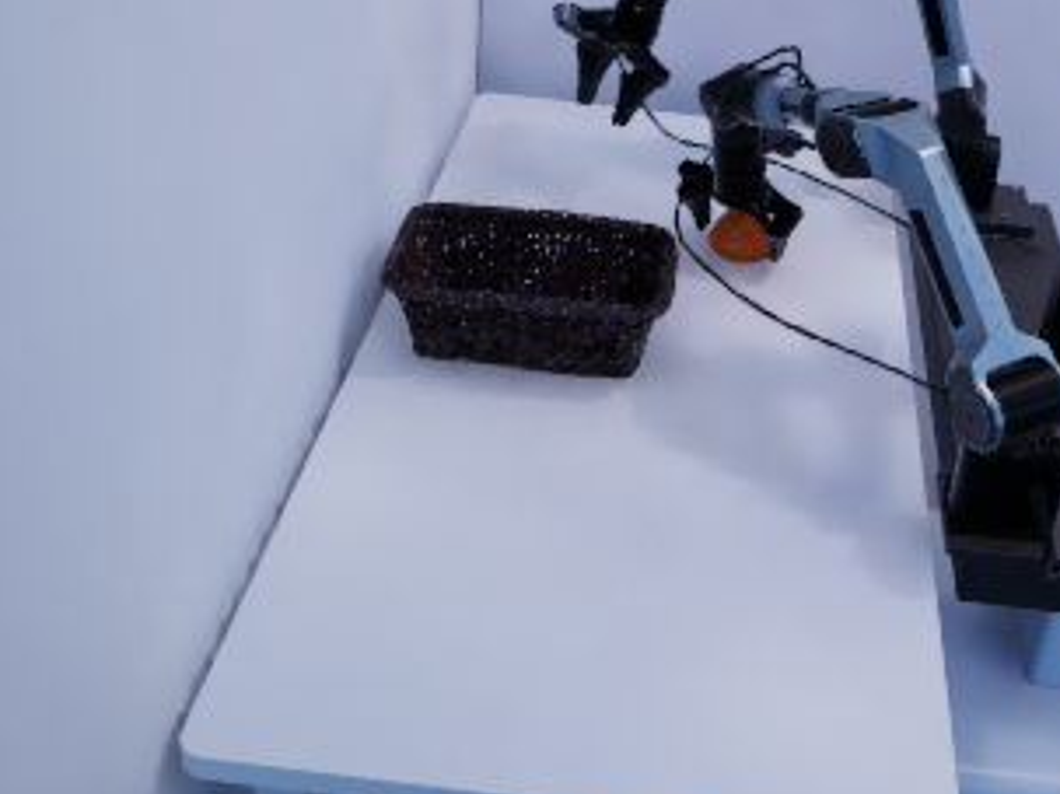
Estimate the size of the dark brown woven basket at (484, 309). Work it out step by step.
True size: about 29.7 cm
Edges: (381, 270), (670, 305)
Size in pixels = sqrt((670 - 381)^2 + (305 - 270)^2) = 291 px
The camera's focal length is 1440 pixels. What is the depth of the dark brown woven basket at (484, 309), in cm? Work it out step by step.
Distance from the camera = focal length * true size / size in pixels = 1440 * 29.7 / 291 = 147.0 cm
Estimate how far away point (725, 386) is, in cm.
151.8
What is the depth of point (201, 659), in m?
1.16
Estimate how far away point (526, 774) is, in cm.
107.8
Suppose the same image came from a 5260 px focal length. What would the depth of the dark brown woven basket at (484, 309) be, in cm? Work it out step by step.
Distance from the camera = focal length * true size / size in pixels = 5260 * 29.7 / 291 = 536.8 cm
